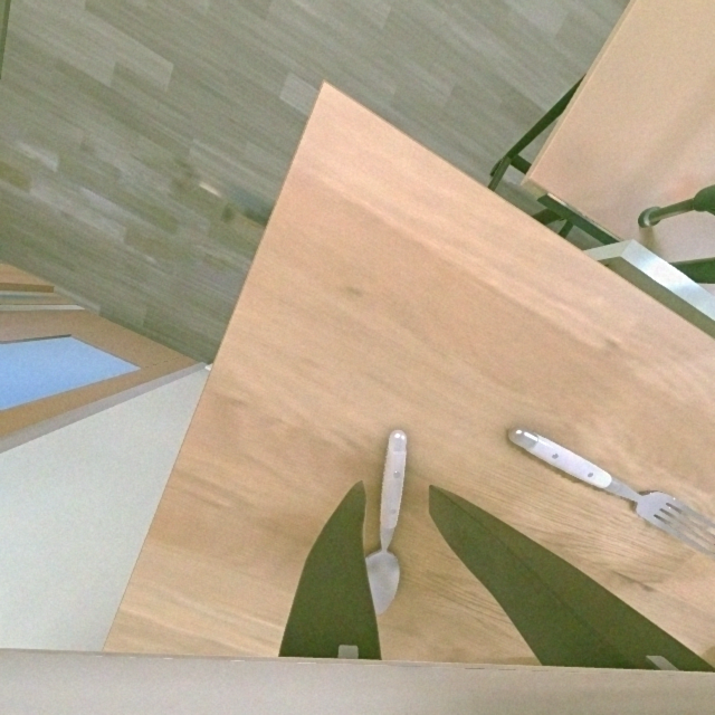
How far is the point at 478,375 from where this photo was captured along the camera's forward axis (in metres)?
0.16

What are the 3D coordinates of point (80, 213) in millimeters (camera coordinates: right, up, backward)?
(-1170, 607, -929)

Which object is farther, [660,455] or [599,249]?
[599,249]

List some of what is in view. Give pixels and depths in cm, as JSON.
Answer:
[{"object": "spoon", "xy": [383, 571], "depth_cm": 19.6}, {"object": "fork", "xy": [550, 449], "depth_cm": 15.9}]

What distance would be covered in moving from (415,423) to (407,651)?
25.9cm

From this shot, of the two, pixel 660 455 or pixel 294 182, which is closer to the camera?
pixel 294 182

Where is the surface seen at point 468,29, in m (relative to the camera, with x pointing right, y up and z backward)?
(0.410, 1.209, -0.810)

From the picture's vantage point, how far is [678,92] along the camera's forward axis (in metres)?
0.24

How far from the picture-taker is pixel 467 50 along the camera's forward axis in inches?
32.43

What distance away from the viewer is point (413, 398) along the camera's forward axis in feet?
0.53

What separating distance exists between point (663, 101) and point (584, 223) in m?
0.13

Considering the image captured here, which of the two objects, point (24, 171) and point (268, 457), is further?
point (24, 171)

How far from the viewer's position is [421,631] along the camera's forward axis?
219 mm

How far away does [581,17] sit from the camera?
31.74 inches

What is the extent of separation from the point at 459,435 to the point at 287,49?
1.41 meters

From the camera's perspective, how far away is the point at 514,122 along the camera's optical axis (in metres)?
0.88

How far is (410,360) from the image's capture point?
15.5cm

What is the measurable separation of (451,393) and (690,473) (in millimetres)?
216
